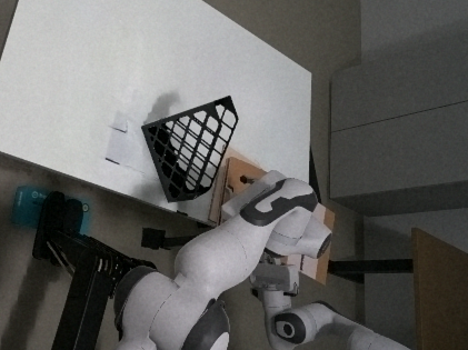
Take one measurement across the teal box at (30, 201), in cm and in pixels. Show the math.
Real size ≈ 15.0 cm
Endpoints: (25, 226), (34, 187)
Apparent size = √((34 − 25)² + (226 − 187)²) = 40 px
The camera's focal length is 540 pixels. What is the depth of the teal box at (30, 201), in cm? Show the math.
Depth = focal length × real size / apparent size = 540 × 15.0 / 40 = 202.5 cm
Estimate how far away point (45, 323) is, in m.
2.006
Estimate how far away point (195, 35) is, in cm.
182.5
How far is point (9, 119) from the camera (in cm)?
130.4
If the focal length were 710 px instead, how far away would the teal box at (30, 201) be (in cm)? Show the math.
Depth = focal length × real size / apparent size = 710 × 15.0 / 40 = 266.2 cm
